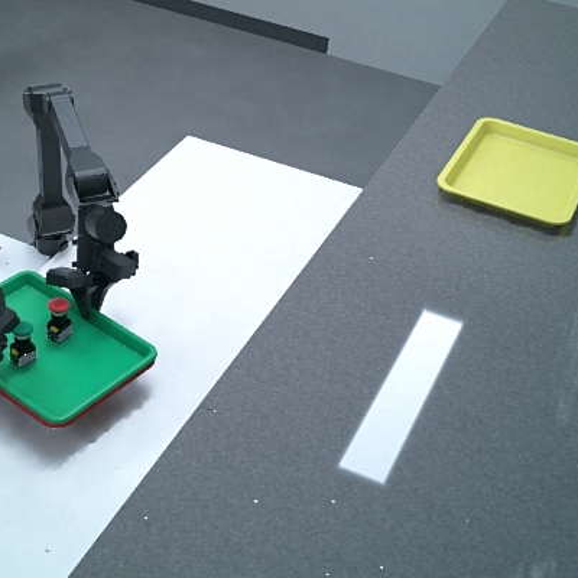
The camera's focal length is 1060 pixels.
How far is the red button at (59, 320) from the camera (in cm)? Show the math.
Real span ~ 8.3 cm
Edge pixels: (59, 297), (59, 343)
Apparent span = 343 - 297 = 46 px
Distance from the camera = focal length * real span / apparent span = 1060 * 8.3 / 46 = 191.3 cm
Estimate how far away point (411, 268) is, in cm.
211.1
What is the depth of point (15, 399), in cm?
174.0
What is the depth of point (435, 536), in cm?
156.1
